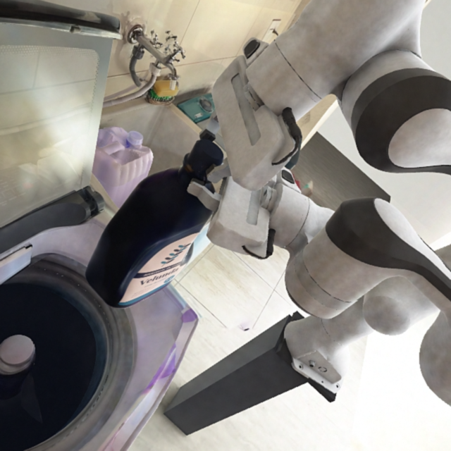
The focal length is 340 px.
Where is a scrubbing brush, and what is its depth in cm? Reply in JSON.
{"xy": [165, 101], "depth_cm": 122.8}
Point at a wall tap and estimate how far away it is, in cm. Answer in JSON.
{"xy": [139, 24], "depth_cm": 89.4}
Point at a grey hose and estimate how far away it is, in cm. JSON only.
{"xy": [134, 59], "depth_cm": 95.2}
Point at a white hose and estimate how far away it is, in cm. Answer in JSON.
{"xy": [145, 87], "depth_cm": 97.7}
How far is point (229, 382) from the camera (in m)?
1.14
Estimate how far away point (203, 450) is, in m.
1.47
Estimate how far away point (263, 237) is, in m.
0.44
